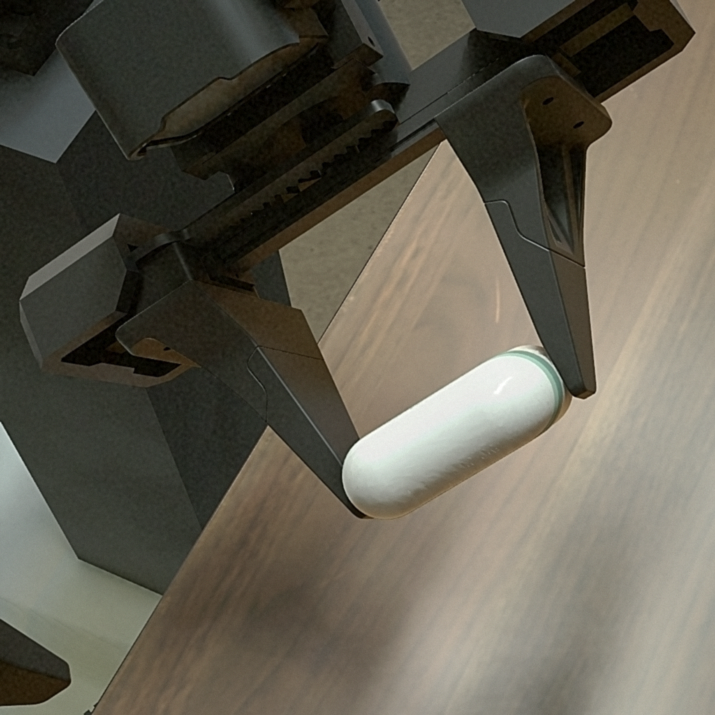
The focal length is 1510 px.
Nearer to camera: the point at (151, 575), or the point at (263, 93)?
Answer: the point at (263, 93)
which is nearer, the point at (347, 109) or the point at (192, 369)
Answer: the point at (347, 109)
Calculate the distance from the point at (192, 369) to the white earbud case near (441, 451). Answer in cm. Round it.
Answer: 52 cm
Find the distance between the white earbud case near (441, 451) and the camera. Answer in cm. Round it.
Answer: 35 cm
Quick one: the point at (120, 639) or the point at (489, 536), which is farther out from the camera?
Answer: the point at (120, 639)
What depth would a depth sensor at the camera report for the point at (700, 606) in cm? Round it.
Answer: 51 cm
